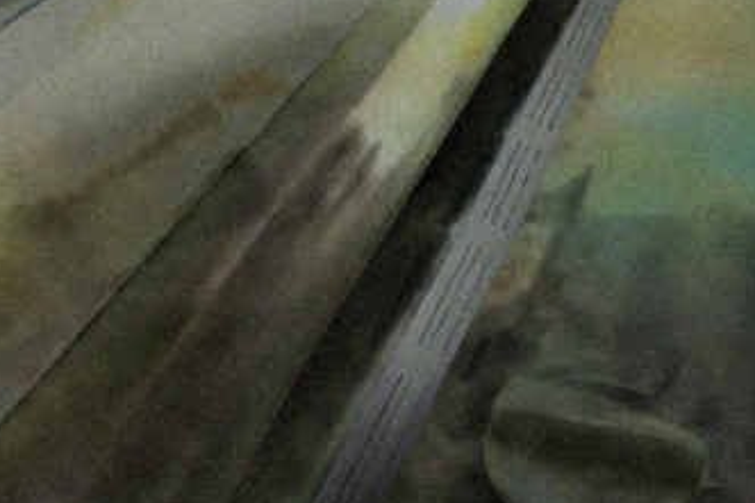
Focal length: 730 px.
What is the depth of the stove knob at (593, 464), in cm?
17.2
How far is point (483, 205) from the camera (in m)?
0.28
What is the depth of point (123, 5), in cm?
59.5
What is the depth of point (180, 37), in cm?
49.6
